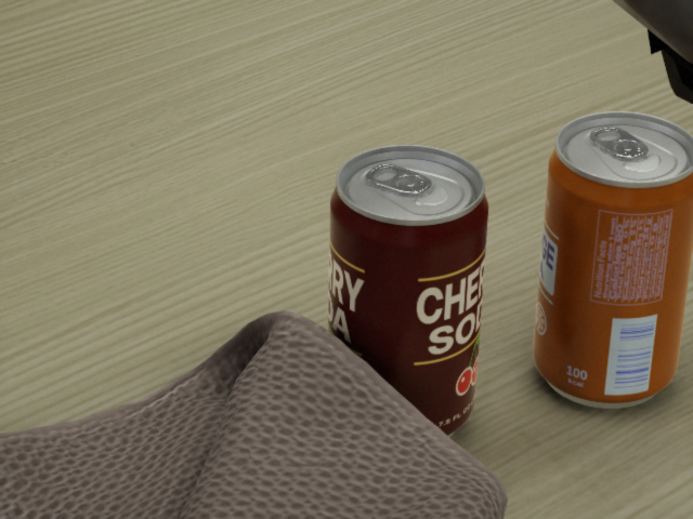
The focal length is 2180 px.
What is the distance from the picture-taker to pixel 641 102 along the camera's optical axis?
1063 millimetres

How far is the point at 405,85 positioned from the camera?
1071mm

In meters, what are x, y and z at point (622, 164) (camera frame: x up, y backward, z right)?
(0.035, -0.807, 0.102)

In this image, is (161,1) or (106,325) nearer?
(106,325)

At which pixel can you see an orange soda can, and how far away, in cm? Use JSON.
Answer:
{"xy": [579, 341], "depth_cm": 83.1}

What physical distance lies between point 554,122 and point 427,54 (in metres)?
0.090

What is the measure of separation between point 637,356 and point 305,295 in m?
0.153

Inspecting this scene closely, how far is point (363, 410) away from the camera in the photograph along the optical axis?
0.770 m

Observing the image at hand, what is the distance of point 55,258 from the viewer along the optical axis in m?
0.931

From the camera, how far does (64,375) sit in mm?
860

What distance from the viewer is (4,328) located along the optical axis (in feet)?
2.910

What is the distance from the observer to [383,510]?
2.378ft

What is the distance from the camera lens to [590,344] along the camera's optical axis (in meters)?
0.830

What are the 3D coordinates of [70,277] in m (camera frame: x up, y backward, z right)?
(-0.008, -0.920, -0.116)

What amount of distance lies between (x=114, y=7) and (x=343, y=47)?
0.414 ft

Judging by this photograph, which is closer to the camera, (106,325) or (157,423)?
(157,423)

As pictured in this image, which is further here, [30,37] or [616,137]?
[30,37]

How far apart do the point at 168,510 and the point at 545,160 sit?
31.6 centimetres
